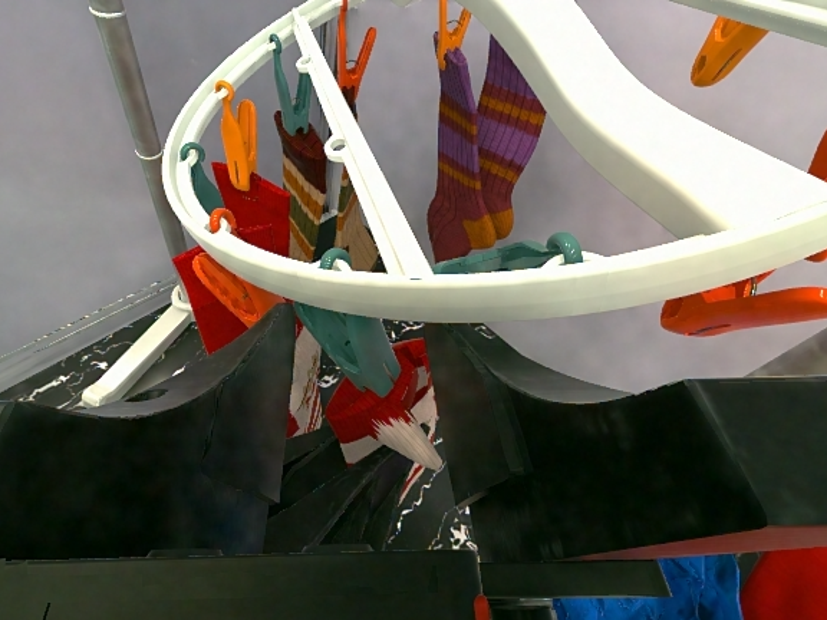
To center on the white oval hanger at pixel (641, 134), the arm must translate right.
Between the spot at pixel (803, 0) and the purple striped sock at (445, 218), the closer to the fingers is the spot at pixel (803, 0).
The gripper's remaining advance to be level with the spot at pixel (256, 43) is 22.7 centimetres.
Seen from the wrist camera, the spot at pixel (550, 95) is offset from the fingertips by 6.4 centimetres to the right.
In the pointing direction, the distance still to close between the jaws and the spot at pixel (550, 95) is 5.2 centimetres.
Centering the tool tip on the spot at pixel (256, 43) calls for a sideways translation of 6.7 centimetres to the left.
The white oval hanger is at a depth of 10.8 centimetres.
